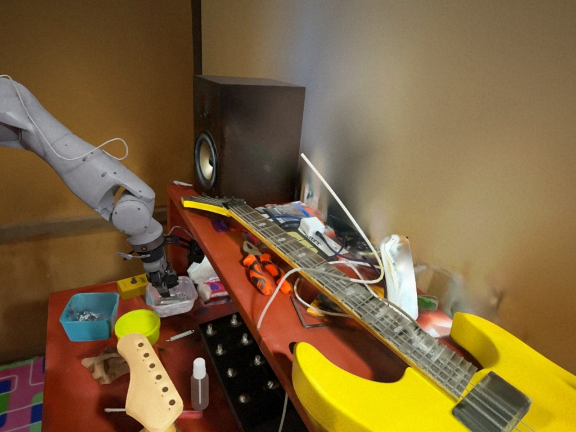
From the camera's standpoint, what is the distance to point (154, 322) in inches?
33.74

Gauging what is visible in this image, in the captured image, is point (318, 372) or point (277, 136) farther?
point (277, 136)

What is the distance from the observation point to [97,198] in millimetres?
783

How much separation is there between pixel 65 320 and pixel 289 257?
58.3 centimetres

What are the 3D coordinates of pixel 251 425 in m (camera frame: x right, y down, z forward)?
(-0.065, 0.369, 0.658)

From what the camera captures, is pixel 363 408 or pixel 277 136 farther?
pixel 277 136

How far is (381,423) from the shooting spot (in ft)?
1.142

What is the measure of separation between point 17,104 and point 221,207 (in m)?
0.440

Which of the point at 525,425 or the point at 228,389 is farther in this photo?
the point at 228,389

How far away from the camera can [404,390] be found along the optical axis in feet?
1.267

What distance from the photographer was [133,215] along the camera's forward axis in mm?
776

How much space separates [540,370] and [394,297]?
186 mm

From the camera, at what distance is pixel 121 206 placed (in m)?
0.764

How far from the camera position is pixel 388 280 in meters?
0.541

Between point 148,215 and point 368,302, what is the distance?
50.8 cm

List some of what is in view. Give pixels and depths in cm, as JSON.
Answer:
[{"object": "blue tub", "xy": [105, 329], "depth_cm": 83.7}, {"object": "pale guitar headstock", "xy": [146, 377], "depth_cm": 60.4}]

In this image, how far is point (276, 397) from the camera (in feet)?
2.320

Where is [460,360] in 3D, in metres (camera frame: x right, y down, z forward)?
(0.190, 0.159, 0.411)
